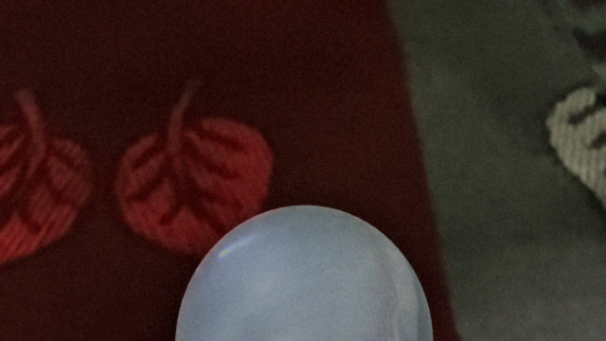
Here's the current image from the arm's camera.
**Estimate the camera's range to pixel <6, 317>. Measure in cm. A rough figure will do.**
14 centimetres

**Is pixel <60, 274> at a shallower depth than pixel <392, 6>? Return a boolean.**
true

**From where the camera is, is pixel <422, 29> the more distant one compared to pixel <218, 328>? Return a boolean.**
true

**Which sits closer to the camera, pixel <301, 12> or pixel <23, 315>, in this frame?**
pixel <23, 315>

